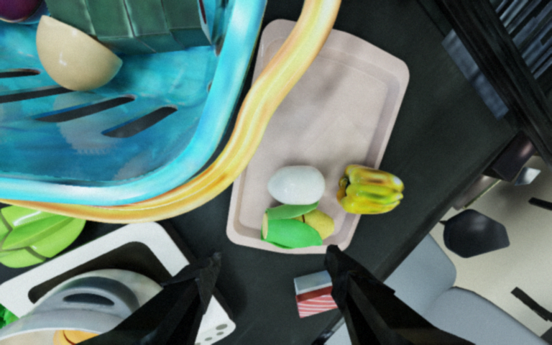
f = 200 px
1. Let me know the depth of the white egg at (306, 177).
Close to 7 in.
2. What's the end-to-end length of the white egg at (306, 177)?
About 2 in.
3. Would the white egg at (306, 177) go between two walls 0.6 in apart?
No.
